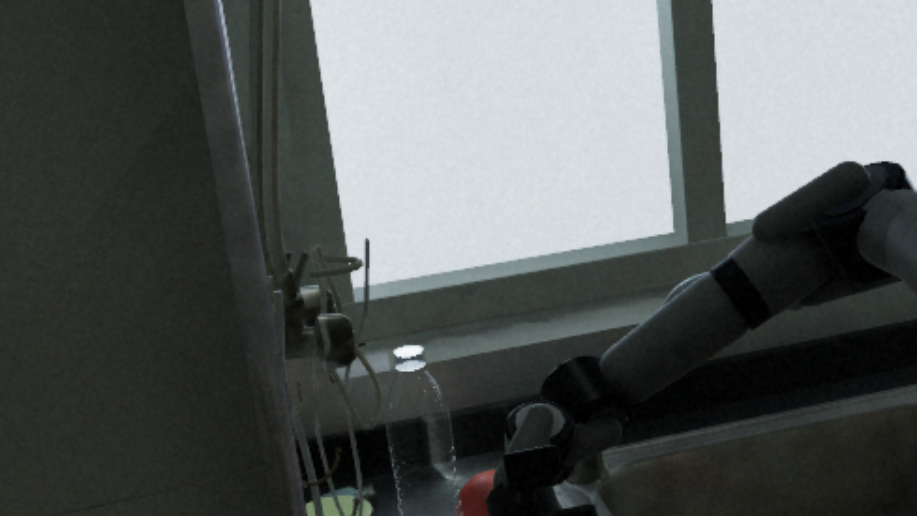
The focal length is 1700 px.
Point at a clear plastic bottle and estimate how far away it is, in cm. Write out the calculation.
Pixel: (422, 509)
Endpoints: (393, 474), (455, 466)
Size in the image = √((455 - 393)² + (474 - 466)²) = 63 px
Real size ≈ 5.9 cm
Distance from the camera = focal length · real size / size in the image = 1700 · 5.9 / 63 = 159.2 cm
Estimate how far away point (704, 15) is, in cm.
191.4
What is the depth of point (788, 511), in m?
1.906
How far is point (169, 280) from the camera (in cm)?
88.8
